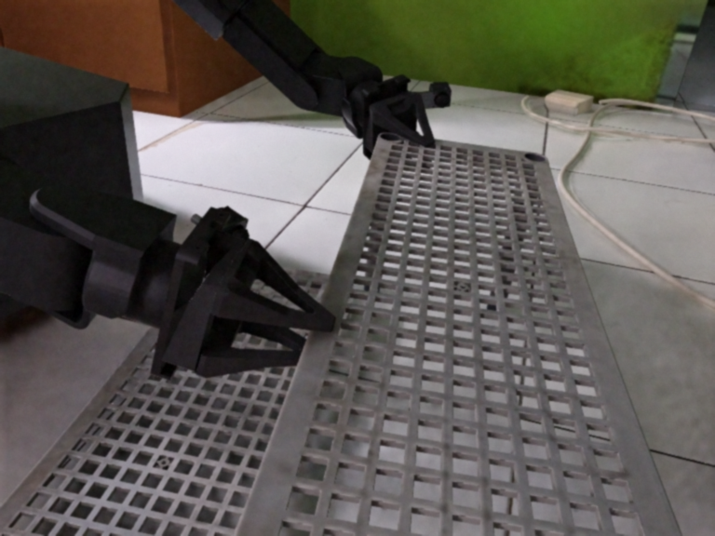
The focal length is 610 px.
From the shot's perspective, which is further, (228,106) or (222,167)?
(228,106)

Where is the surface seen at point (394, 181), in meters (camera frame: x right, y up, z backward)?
(0.038, 0.089, -0.632)

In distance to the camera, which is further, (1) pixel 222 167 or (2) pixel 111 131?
(1) pixel 222 167

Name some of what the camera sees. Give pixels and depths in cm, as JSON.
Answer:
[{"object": "white power cord", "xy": [628, 102], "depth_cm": 173.8}, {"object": "grey grid shelf", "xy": [102, 395], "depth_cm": 58.9}, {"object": "power socket box", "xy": [552, 103], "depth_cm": 170.6}]

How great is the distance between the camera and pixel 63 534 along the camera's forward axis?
1.656 feet

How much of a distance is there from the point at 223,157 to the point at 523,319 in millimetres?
941

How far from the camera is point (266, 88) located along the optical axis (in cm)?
172.7

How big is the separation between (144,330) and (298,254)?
268 millimetres

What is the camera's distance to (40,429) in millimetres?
600

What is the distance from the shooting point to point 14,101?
69.8cm

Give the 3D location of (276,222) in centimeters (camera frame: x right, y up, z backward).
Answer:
(-13.5, 7.5, -101.6)

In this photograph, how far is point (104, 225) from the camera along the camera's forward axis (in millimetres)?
366

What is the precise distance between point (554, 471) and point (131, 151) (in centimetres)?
67.1

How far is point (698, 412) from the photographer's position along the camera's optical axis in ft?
2.232

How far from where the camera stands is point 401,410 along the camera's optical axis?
0.343m

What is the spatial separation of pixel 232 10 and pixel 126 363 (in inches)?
17.80

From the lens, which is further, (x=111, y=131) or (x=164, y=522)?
(x=111, y=131)

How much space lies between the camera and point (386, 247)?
51.3 centimetres
